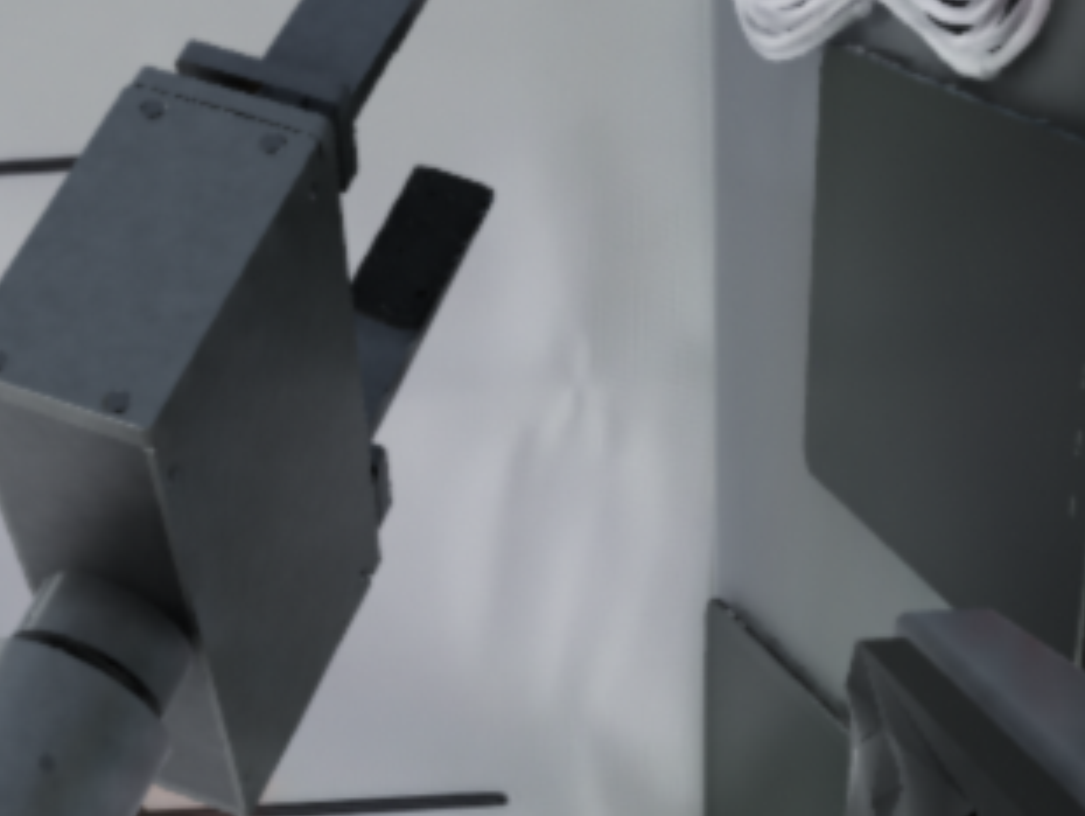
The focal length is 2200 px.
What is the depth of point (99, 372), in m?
0.413
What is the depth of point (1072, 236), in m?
0.505
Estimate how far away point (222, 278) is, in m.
0.422
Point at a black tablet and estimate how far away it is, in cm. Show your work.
Pixel: (936, 330)
Opposite edges: (933, 587), (986, 98)
Span in the image = √((986 - 933)² + (587 - 98)²) = 492 px
True span ≈ 13.2 cm
Distance from the camera = focal length · true span / span in the image = 2200 · 13.2 / 492 = 59.0 cm
